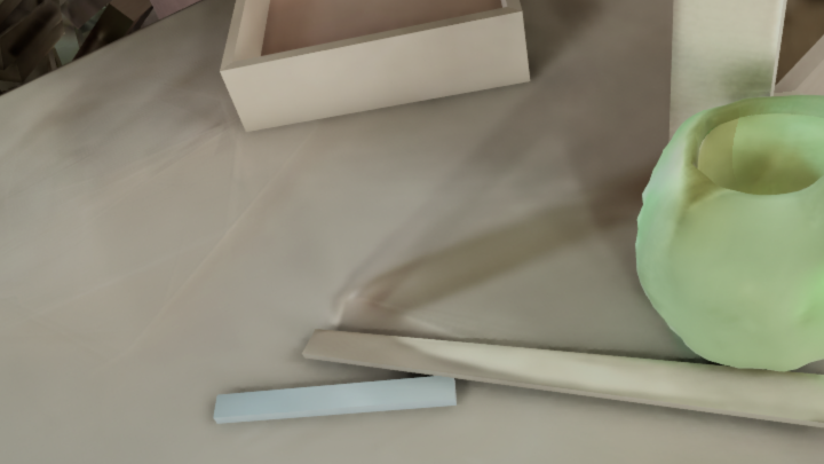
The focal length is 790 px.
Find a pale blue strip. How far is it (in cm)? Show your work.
Pixel: (407, 395)
Edges: (215, 408), (455, 389)
Size in the image = √((455 − 215)² + (408 − 389)²) = 241 px
Physical size ≈ 12.2 cm
Distance from the camera = focal length × physical size ÷ size in the image = 790 × 12.2 ÷ 241 = 40.0 cm
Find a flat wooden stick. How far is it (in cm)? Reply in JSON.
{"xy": [789, 404], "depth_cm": 32.6}
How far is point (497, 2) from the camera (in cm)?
58.1
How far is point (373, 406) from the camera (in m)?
0.384
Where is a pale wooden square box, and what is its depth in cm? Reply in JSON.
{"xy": [425, 15], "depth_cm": 59.6}
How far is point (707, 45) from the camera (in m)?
0.350
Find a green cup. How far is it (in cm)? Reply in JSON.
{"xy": [808, 207], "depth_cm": 27.5}
